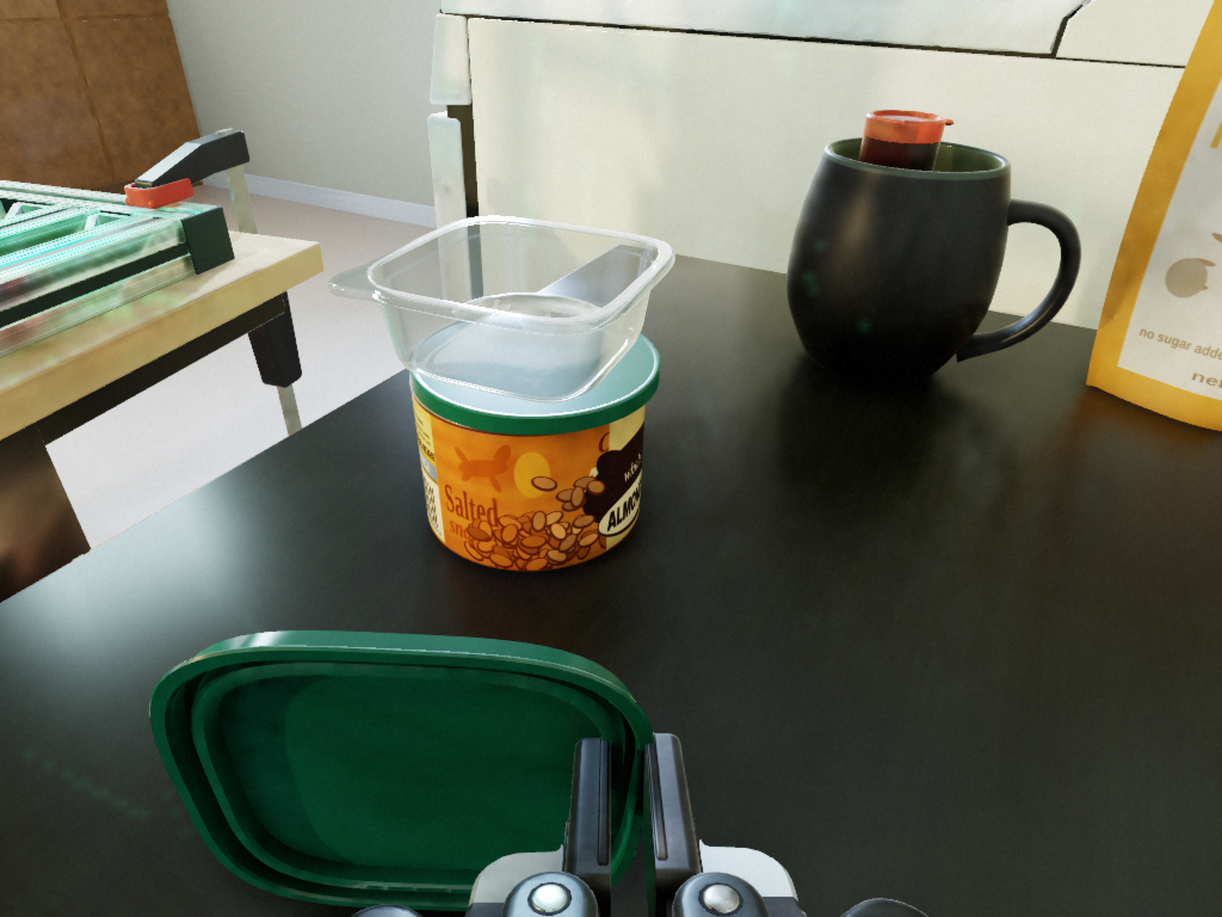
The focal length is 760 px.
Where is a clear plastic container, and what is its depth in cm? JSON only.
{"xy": [456, 262], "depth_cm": 28.3}
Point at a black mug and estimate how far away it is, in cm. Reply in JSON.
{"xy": [920, 290], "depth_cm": 35.6}
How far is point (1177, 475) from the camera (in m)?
0.337
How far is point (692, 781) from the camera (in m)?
0.204
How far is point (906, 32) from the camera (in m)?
0.548
